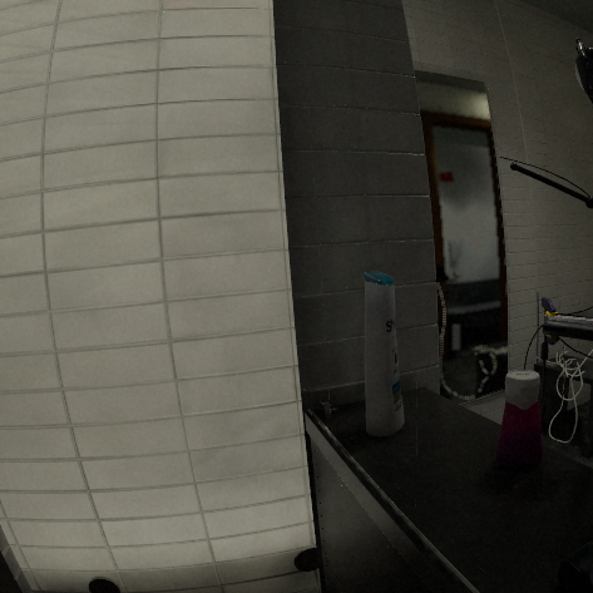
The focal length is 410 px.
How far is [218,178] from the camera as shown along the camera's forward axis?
722 mm

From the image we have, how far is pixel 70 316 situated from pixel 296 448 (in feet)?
1.672

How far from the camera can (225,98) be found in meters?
0.710

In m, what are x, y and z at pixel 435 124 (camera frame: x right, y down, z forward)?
(0.694, -0.863, 1.843)

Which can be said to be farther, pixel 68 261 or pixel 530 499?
pixel 68 261

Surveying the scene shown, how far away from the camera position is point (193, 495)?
0.753m

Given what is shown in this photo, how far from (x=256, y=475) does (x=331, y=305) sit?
40.9 centimetres

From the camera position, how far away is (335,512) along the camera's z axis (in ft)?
1.770

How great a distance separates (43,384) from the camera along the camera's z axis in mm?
669

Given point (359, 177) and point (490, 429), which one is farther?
point (359, 177)

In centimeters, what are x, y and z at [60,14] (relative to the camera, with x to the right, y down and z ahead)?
(-50.2, -57.8, 60.8)

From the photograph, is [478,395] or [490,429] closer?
[490,429]

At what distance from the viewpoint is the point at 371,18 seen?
1.998ft

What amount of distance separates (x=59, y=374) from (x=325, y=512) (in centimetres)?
53.7

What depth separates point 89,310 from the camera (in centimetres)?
68.4

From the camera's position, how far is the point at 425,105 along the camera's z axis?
182.1cm

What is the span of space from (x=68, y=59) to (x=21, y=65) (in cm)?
10.7
